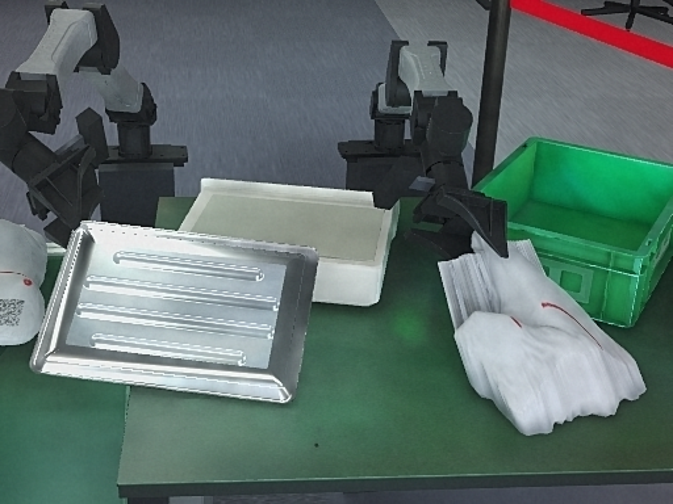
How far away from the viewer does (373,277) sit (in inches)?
58.35

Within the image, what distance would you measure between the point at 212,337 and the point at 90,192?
0.31 meters

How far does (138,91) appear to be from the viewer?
1.91 m

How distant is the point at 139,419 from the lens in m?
1.25

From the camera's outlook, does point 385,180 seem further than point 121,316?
Yes

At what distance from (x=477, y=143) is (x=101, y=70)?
66.41 inches

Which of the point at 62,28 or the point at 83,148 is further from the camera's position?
the point at 62,28

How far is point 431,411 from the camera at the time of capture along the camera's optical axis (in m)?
1.29

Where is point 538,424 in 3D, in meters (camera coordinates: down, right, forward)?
(0.208, 0.242, 1.264)

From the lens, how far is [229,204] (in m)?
1.65

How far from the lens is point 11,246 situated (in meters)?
1.62

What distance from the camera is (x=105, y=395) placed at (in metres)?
1.43

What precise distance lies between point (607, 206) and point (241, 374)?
837 millimetres

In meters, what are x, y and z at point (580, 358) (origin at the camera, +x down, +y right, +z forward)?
(0.132, 0.301, 1.299)

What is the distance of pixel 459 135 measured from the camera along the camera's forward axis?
1425 mm

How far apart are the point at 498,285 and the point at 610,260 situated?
0.17m

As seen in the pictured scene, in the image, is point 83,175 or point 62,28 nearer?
point 83,175
